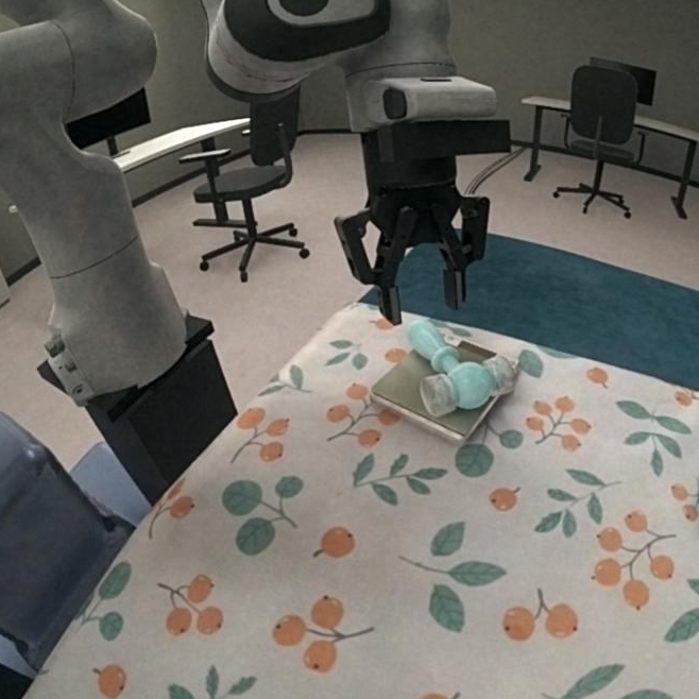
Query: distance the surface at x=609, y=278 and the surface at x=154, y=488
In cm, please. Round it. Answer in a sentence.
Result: I'd say 70cm.
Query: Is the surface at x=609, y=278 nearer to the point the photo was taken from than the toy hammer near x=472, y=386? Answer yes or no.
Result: No
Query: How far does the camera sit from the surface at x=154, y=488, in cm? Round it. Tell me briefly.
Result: 55cm, roughly.
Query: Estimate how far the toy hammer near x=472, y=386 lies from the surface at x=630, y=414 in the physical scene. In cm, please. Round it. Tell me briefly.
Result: 17cm or so.
